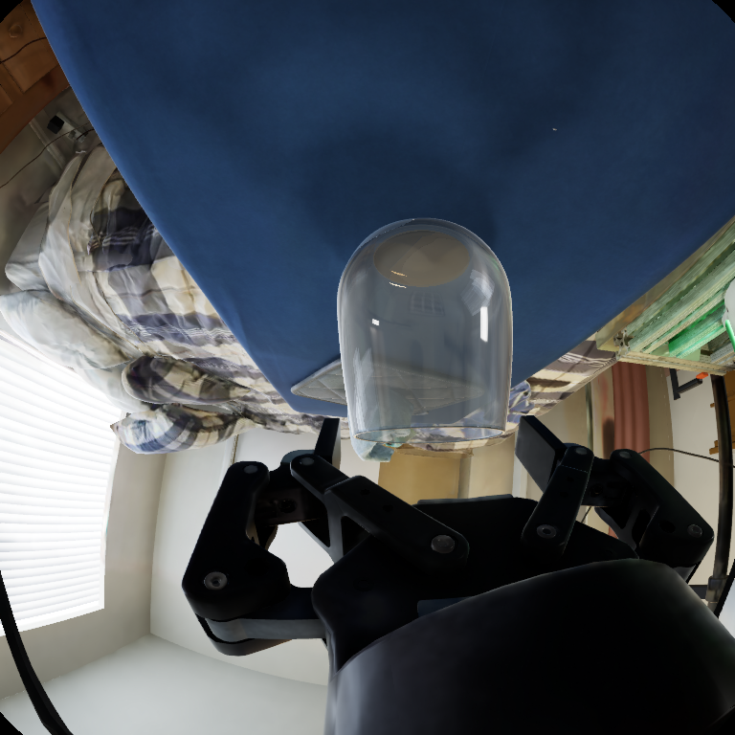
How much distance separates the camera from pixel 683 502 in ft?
0.23

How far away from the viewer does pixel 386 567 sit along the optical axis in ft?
0.23

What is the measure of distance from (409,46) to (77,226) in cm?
87.9

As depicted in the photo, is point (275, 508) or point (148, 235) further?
point (148, 235)

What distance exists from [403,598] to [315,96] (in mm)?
155

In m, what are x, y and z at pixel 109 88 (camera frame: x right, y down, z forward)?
(-0.106, -0.115, 0.081)

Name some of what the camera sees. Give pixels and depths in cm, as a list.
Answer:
- white pillow (45,317): 64.6 cm
- plaid pillow (163,430): 142.6 cm
- clear cup (417,330): 13.0 cm

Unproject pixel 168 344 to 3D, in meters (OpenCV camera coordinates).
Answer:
(-0.585, -0.069, 0.907)

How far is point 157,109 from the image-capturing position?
0.10 metres

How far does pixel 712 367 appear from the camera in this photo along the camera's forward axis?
367 mm

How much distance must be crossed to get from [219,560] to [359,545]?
3.4cm

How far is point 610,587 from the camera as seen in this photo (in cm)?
2.9

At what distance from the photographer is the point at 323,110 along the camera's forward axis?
106 mm

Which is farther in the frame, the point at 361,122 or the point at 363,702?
the point at 361,122

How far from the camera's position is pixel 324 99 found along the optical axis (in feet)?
0.33

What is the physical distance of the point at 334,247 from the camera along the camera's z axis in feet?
0.63

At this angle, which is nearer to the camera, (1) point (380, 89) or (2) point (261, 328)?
(1) point (380, 89)

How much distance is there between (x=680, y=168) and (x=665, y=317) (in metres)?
0.29
